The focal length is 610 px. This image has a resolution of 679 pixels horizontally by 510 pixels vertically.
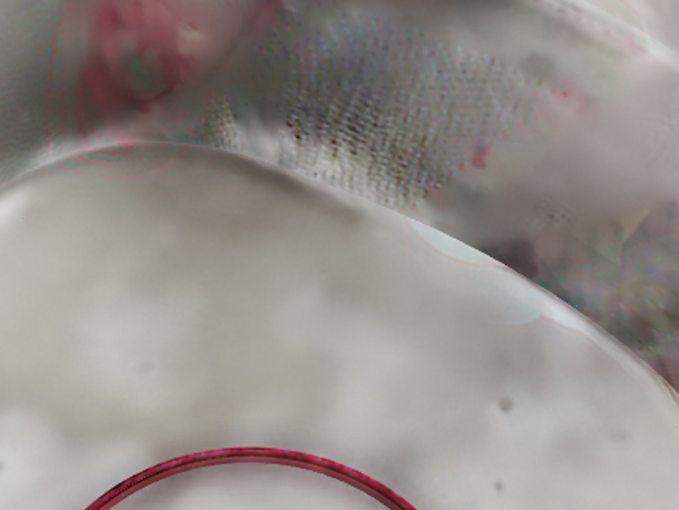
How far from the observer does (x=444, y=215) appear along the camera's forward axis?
0.196 meters

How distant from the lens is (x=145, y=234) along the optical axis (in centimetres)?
18.8

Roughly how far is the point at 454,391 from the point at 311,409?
0.042 m

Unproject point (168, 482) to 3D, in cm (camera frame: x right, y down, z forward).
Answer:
(-4.5, 6.0, 15.1)

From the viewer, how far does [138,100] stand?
0.630 feet

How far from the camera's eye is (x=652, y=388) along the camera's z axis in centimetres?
18.3

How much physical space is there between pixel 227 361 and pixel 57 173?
3.64 inches

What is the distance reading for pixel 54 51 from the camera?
0.168 m

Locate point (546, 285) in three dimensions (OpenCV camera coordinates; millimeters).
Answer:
(68, 9, 195)

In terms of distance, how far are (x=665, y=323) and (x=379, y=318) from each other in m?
0.091

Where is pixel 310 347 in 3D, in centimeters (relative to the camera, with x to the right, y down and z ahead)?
(-0.8, 2.7, 17.6)

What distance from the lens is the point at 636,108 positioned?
13.8 centimetres

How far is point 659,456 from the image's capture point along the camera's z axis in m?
0.172

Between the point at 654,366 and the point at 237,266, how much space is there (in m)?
0.142

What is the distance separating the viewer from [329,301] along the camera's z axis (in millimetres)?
184

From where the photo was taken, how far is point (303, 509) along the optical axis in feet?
0.499

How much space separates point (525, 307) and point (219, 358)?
0.321 ft
